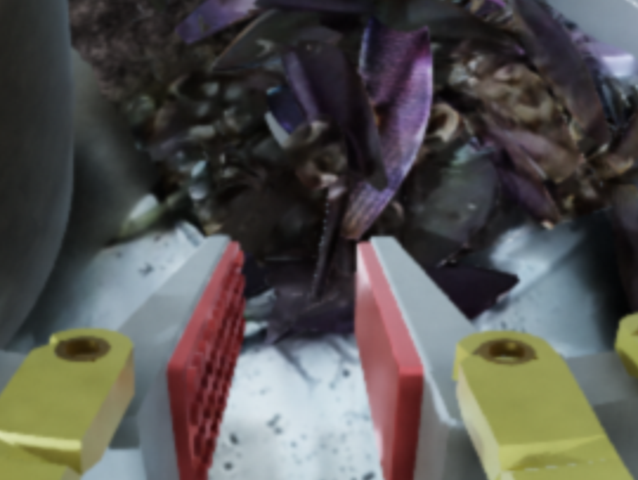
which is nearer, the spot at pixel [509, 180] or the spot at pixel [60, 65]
the spot at pixel [60, 65]
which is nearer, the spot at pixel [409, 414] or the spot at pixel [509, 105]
the spot at pixel [409, 414]
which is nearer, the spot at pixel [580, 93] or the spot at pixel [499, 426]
the spot at pixel [499, 426]
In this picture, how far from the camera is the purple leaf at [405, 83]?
18.1 cm
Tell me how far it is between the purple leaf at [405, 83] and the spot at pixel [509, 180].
4.9 cm
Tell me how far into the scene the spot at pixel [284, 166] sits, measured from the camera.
18.5 cm
